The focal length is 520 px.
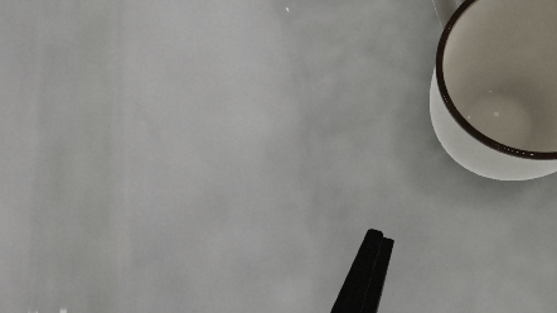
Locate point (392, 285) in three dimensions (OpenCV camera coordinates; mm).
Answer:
(62, 71, 285)

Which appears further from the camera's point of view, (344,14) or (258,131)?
(344,14)

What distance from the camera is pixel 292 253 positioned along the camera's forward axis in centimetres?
27.9

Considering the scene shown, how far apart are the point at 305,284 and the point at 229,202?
2.65 inches

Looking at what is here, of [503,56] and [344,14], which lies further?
[344,14]

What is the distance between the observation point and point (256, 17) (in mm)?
322

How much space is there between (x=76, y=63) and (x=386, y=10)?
19.4 centimetres

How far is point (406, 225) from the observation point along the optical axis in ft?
0.963

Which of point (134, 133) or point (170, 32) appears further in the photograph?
point (170, 32)

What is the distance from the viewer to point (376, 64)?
320mm

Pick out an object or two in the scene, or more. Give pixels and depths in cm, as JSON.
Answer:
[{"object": "white cup", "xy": [553, 48], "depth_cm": 25.8}]

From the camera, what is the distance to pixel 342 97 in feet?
1.051

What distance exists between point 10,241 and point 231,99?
0.130 m

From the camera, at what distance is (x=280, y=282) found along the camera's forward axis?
0.264m

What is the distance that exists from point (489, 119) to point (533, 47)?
1.76 inches

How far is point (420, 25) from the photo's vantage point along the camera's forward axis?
1.043 feet

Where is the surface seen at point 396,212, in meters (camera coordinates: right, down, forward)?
(0.067, 0.032, 0.297)

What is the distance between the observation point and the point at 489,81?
0.956ft
